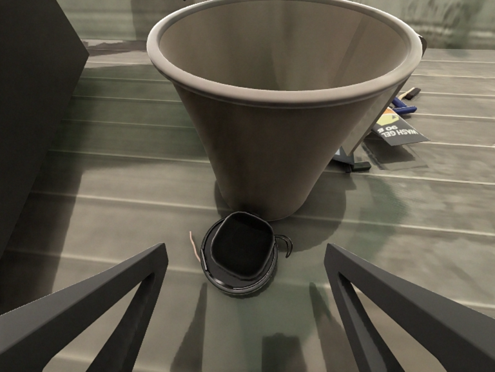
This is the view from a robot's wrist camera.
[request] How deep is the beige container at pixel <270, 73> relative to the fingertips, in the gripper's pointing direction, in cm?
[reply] Around 12.6 cm
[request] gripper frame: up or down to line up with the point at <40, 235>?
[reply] Down
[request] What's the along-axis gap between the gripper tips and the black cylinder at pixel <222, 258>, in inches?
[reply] Around 1.0 in
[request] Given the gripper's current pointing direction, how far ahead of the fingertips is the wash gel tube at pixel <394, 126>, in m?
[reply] Around 0.155 m
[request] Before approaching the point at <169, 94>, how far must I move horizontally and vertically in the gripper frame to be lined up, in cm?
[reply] Left: 13.7 cm, up: 9.2 cm
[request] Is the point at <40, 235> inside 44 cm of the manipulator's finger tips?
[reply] Yes
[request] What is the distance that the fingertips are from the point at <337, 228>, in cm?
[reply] Around 12.7 cm
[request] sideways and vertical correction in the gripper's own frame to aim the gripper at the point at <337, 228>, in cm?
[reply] Right: 9.2 cm, down: 4.0 cm
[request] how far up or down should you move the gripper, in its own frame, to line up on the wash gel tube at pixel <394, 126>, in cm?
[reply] Up: 5.1 cm
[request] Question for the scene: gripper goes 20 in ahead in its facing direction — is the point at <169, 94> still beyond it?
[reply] No
